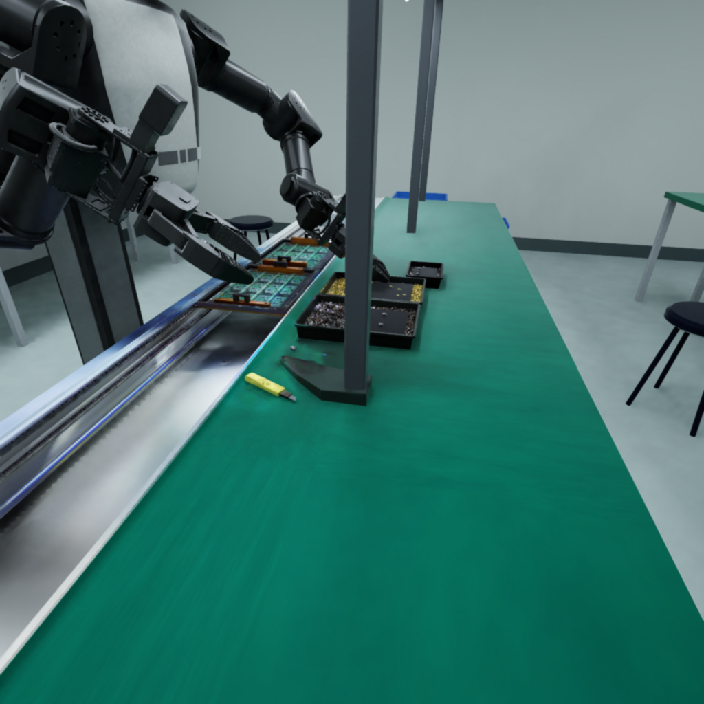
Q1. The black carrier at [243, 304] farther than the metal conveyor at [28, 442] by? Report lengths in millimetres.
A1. 411

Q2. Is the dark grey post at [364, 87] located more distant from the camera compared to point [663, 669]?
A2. yes

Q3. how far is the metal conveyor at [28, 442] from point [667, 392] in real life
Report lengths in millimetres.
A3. 2510

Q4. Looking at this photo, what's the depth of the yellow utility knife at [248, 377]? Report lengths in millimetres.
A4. 770

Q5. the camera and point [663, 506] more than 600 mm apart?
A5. yes

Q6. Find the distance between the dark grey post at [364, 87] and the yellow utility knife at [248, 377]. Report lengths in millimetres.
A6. 476

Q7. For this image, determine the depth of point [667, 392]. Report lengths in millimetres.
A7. 2154

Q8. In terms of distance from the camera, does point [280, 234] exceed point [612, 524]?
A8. yes

